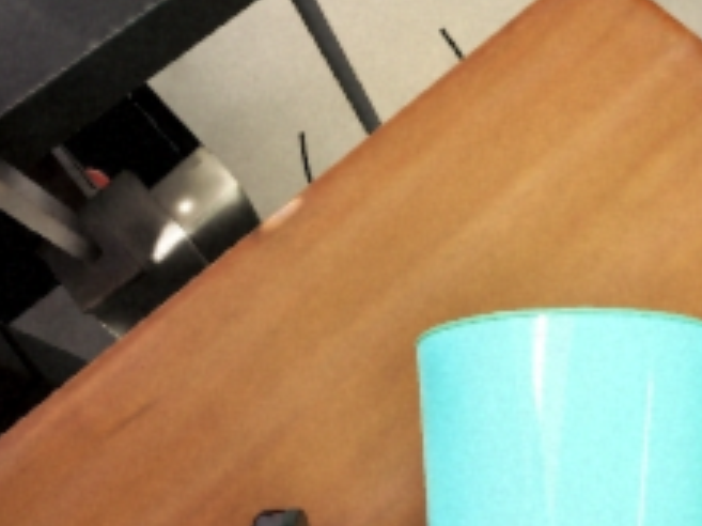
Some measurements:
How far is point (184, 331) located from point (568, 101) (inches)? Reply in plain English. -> Roughly 3.7 in.
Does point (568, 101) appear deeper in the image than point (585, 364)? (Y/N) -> Y
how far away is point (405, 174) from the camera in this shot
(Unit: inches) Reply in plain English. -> Looks like 6.2 in.
